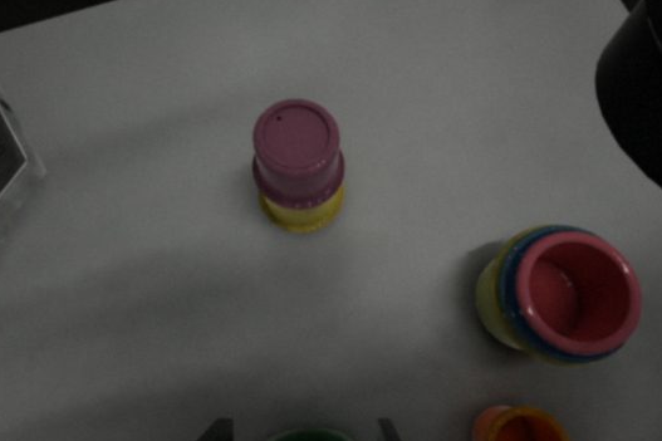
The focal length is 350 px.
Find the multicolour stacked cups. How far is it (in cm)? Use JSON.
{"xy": [500, 331], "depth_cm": 23.1}
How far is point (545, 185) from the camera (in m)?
0.274
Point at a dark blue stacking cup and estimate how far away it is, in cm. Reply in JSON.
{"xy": [560, 353], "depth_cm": 19.2}
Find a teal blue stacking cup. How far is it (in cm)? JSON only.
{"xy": [534, 344], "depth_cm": 19.7}
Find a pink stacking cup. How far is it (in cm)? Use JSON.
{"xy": [295, 175], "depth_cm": 19.1}
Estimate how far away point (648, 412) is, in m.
0.241
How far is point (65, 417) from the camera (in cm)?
23.6
